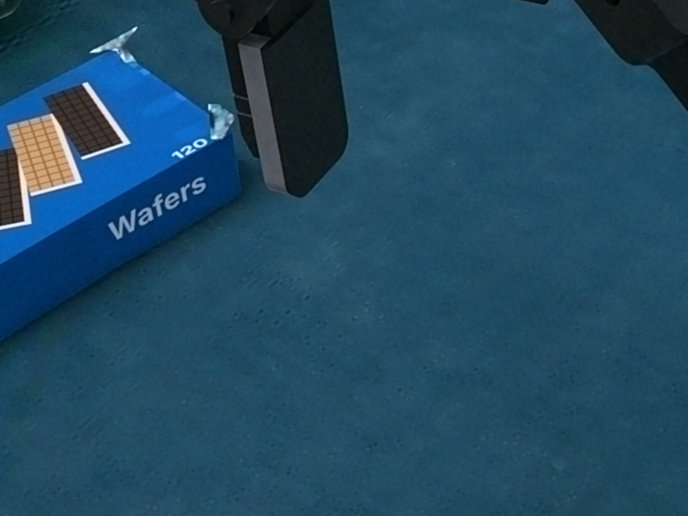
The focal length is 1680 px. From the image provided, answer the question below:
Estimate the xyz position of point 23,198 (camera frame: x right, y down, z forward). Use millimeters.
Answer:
(-133, -25, 704)

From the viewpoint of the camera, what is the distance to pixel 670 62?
0.265 meters

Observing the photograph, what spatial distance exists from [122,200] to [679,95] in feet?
1.504

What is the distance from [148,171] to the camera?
2.332 feet

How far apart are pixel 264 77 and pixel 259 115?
10 mm

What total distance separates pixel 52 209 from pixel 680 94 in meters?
0.462

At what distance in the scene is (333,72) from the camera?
0.338 m

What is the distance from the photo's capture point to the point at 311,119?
0.335 m

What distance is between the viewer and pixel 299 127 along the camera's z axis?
332 mm

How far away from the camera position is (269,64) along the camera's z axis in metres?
0.317

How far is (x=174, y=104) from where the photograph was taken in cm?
74.7

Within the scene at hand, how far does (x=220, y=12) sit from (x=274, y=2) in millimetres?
10

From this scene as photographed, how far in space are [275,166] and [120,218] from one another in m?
0.381

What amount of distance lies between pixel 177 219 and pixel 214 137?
3.9cm

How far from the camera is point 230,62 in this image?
1.078 ft

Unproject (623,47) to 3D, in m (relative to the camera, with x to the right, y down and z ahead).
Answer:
(0.044, -0.033, 0.262)

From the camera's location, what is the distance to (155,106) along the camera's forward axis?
0.747 metres

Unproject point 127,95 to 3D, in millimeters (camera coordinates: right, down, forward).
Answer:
(-97, -73, 756)
